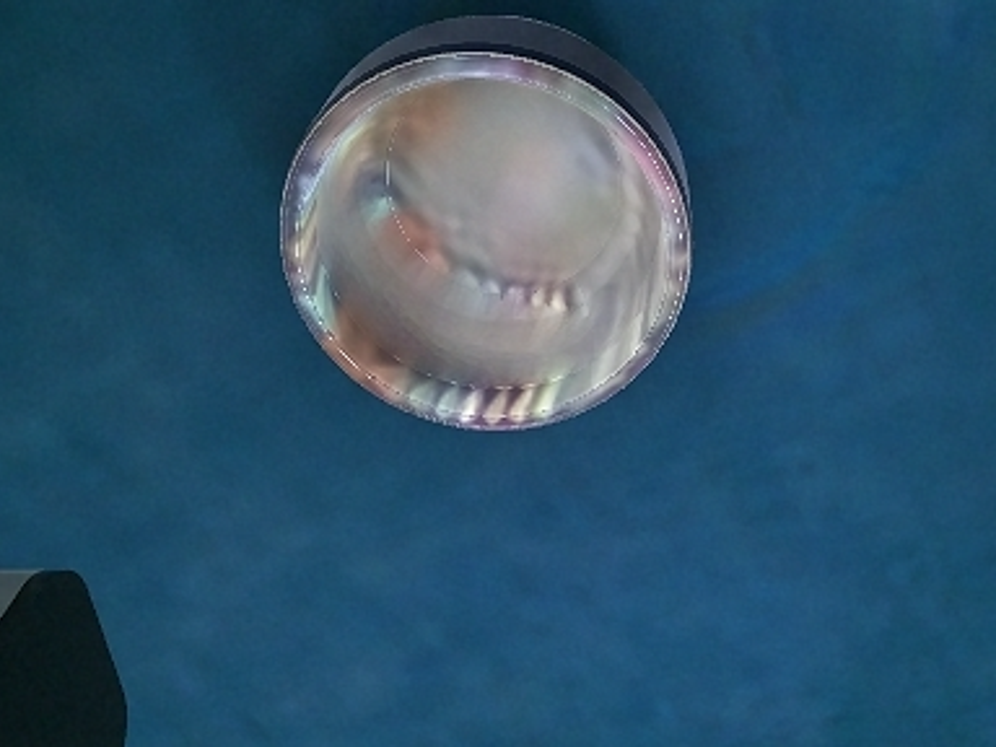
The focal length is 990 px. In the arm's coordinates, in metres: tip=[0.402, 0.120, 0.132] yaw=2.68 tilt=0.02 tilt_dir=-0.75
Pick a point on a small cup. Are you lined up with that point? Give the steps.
Small cup: at (522, 203)
Going straight down, the gripper lands at: (600, 197)
Error right in the image ≈ -0.014 m
Error up in the image ≈ -0.001 m
Image right, in the arm's axes = (cos(yaw), sin(yaw)) = (cos(2.68), sin(2.68)) = (-0.895, 0.445)
Image up, in the arm's axes = (-sin(yaw), cos(yaw)) = (-0.445, -0.895)
Move = error right × image right + error up × image up = -0.014 × (-0.895, 0.445) + (-0.001) × (-0.445, -0.895) = (0.013, -0.005) m
New position = tip + move = (0.402, 0.120) + (0.013, -0.005) = (0.415, 0.115) m
Length of the move = √(0.013² + (-0.005)²) = 0.014 m
Lined up (within 0.02 m)? 0.014 < 0.02, so yes
